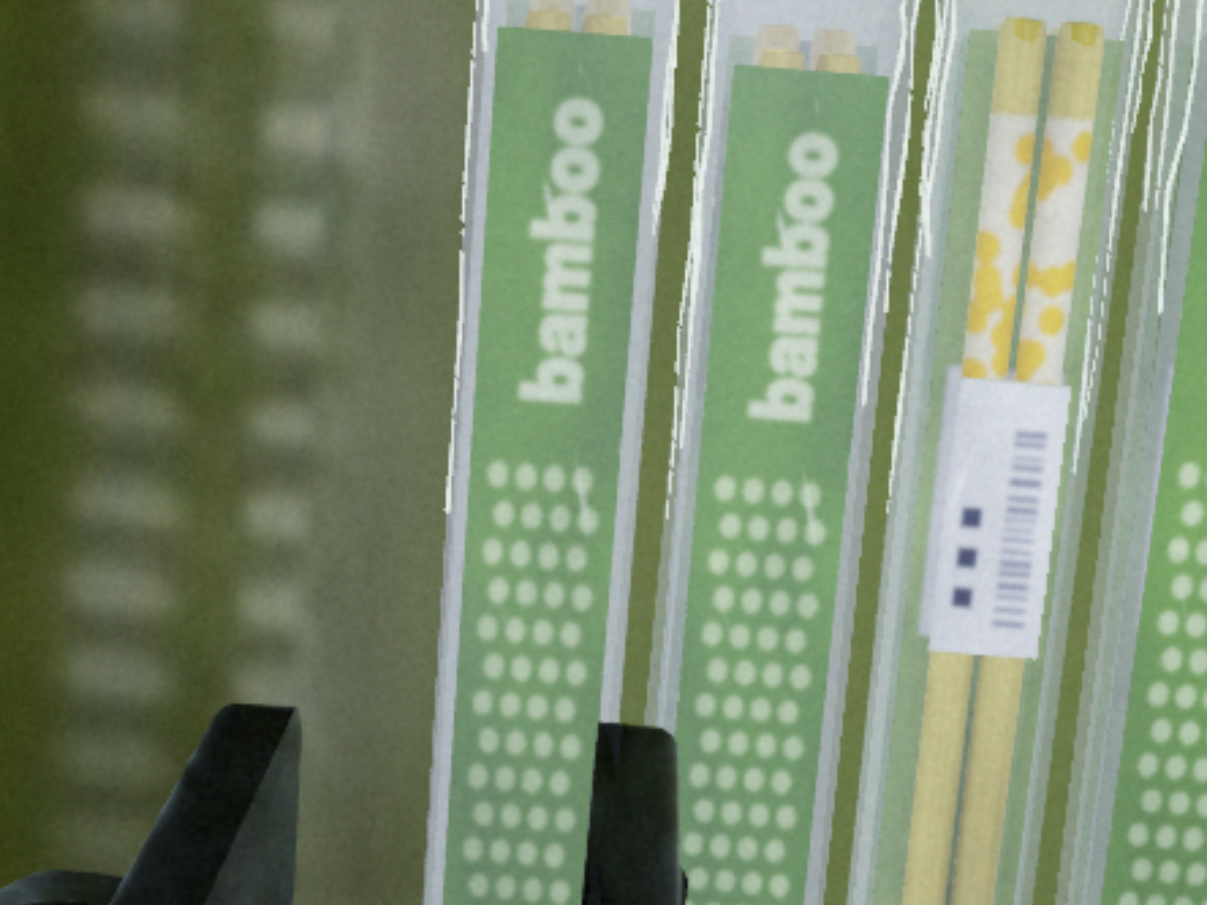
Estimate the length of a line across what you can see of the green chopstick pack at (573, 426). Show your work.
Real size ≈ 2.4 cm
Endpoints: (451, 417), (641, 432)
Apparent size = √((641 − 451)² + (432 − 417)²) = 191 px
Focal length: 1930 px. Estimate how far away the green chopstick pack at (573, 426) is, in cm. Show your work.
Depth = focal length × real size / apparent size = 1930 × 2.4 / 191 = 24.3 cm
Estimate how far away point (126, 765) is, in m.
0.277
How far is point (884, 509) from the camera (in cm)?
26.7
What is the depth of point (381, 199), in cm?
26.0
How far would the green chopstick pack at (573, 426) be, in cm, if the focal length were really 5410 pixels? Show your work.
Depth = focal length × real size / apparent size = 5410 × 2.4 / 191 = 68.0 cm
